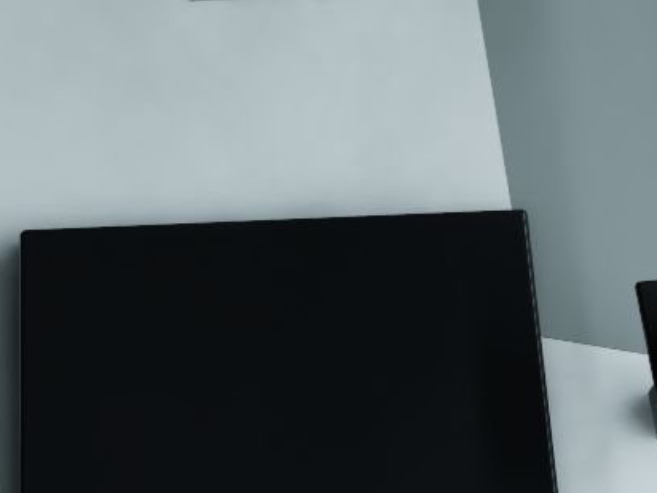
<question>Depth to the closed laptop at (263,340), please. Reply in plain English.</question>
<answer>It's 133 centimetres away.</answer>
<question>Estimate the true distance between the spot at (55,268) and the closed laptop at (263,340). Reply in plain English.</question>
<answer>16 centimetres</answer>
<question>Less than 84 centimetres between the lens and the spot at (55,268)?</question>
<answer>no</answer>
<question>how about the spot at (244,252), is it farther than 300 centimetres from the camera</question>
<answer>no</answer>
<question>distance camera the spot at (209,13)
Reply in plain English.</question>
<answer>About 145 centimetres from the camera.</answer>
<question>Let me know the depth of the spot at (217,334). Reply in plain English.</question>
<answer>Looks like 133 centimetres.</answer>
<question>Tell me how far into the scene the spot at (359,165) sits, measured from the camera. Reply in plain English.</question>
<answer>About 141 centimetres.</answer>
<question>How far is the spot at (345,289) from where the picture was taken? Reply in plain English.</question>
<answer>It's about 134 centimetres away.</answer>
